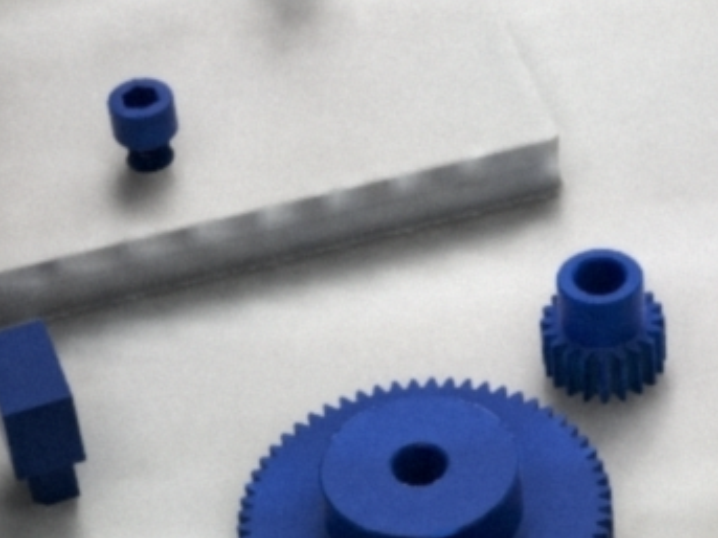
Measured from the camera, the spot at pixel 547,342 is 0.547 m away.
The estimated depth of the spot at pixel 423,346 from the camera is 0.562 m.
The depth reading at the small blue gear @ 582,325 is 0.540 m.
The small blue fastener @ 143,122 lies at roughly 0.576 m from the camera.
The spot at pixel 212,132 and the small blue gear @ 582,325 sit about 0.093 m from each other.
